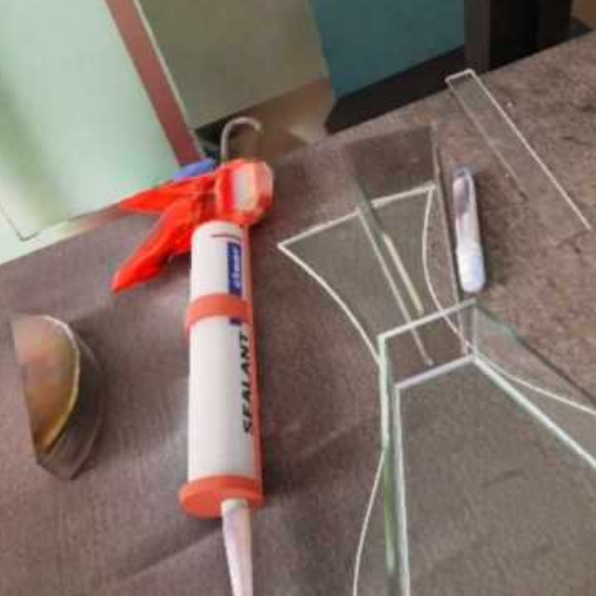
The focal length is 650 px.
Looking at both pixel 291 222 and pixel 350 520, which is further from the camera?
pixel 291 222

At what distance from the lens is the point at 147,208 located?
58.9 cm

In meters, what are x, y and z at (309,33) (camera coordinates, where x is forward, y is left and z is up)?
(1.727, -0.031, 0.725)

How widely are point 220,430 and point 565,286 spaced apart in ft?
0.879

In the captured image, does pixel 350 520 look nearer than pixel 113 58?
Yes

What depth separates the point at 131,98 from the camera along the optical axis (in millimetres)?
1316

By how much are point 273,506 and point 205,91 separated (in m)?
1.527

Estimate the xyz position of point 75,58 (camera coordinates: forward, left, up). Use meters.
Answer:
(1.245, 0.444, 0.477)

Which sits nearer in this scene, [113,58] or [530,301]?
[530,301]

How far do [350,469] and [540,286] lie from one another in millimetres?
194

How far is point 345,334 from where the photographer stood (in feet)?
1.622

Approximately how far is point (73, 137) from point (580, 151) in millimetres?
1091

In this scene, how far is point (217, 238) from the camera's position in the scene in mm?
514

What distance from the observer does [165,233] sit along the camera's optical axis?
551 millimetres

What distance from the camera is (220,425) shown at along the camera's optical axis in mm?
423

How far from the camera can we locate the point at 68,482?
18.72 inches

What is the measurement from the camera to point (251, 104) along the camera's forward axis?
1.845 metres
